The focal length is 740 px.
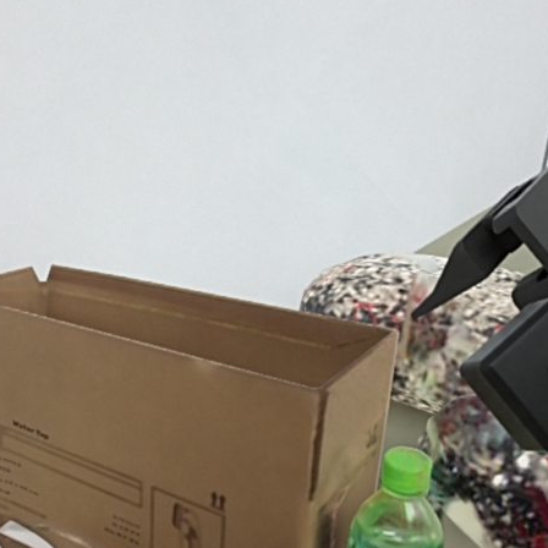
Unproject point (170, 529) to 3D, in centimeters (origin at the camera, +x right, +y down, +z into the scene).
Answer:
(-7.7, 19.2, 53.8)

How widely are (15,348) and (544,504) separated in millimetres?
464

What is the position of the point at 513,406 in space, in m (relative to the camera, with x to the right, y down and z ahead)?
(0.083, 0.047, 0.264)

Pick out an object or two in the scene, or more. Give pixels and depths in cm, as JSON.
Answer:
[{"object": "tea bottle", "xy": [403, 537], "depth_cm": 46.3}, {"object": "brown cardboard box", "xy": [118, 420], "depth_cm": 53.7}]

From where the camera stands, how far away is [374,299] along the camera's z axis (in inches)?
38.99

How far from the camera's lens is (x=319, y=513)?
0.486 m

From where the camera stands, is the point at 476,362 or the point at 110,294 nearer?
the point at 476,362

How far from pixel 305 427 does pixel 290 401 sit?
0.018 metres

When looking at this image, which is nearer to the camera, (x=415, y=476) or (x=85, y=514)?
(x=415, y=476)

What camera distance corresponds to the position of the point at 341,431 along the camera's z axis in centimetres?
49.5

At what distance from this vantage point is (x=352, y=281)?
1.024 metres

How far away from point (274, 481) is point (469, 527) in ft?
0.980

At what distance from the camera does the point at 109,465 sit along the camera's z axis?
554 millimetres

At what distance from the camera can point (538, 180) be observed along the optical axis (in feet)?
1.108

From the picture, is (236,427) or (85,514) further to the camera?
(85,514)

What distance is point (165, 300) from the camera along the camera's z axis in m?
0.645

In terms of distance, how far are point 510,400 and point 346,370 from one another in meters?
0.226

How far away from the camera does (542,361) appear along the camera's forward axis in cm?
26.7
